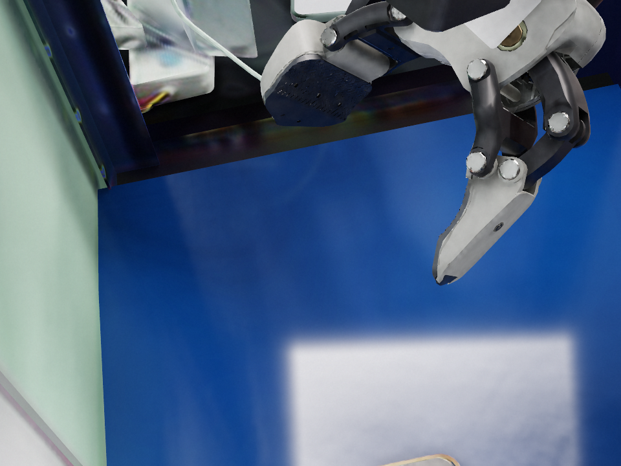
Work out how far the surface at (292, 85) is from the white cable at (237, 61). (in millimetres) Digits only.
241

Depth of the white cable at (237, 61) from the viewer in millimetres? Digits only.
601

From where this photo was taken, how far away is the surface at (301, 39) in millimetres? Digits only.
362

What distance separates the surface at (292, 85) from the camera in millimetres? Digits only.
370

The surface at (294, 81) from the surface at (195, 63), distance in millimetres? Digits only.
330

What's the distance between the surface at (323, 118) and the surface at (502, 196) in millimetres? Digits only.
109

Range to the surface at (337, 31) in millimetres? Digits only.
357

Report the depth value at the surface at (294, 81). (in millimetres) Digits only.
370

